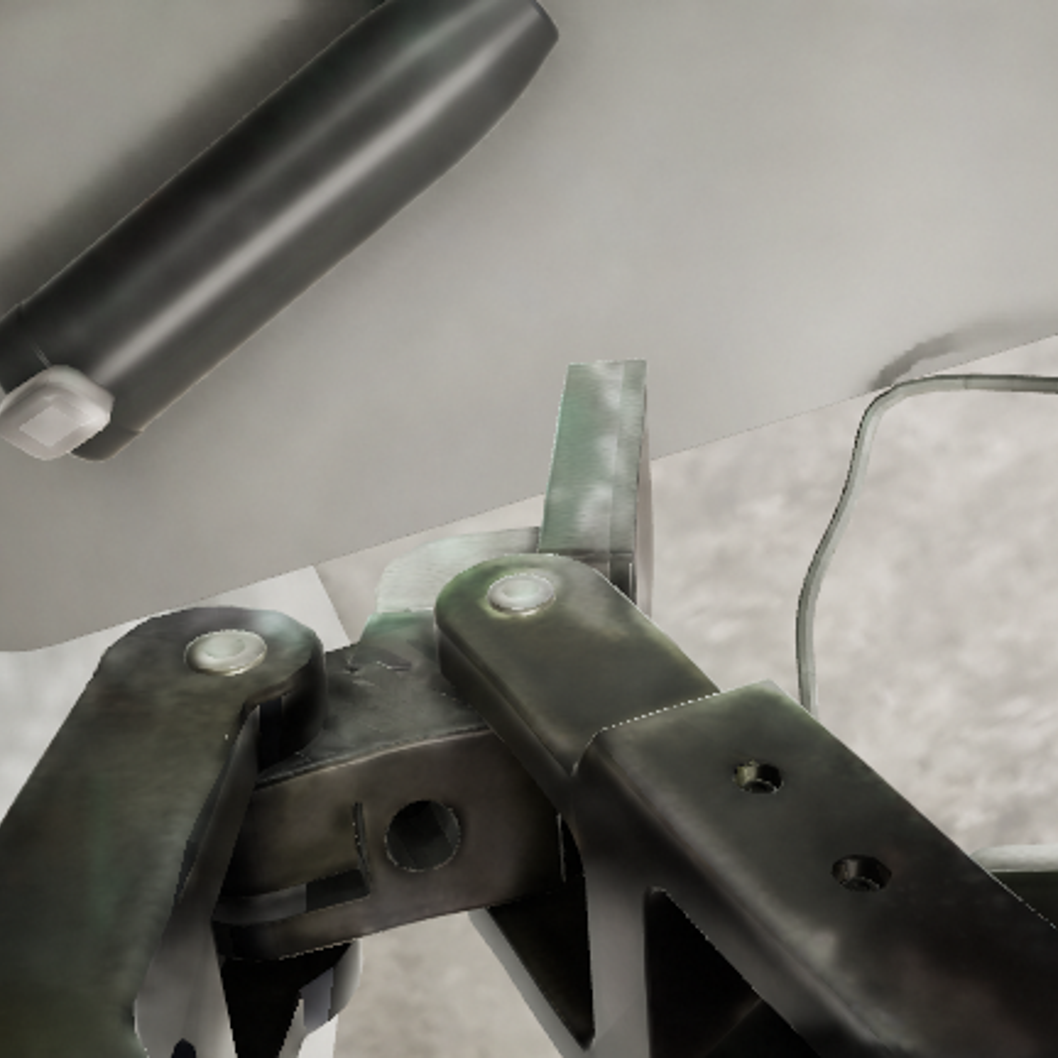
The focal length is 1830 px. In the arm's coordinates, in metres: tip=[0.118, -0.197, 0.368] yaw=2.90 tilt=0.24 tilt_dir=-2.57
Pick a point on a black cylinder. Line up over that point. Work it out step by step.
Black cylinder: pixel (329, 189)
Where the gripper would land: (609, 85)
Error right in the image: about -0.069 m
Error up in the image: about -0.016 m
Image right, in the arm's axes = (cos(yaw), sin(yaw)) = (cos(2.90), sin(2.90)) = (-0.971, 0.239)
Image up, in the arm's axes = (-sin(yaw), cos(yaw)) = (-0.239, -0.971)
Move = error right * image right + error up * image up = -0.069 * (-0.971, 0.239) + (-0.016) * (-0.239, -0.971) = (0.071, -0.001) m
Target = tip + move = (0.118, -0.197) + (0.071, -0.001) = (0.189, -0.198) m
Length of the move = sqrt(0.071^2 + (-0.001)^2) = 0.071 m
Lined up to begin with (within 0.02 m)? 0.071 >= 0.02, so no
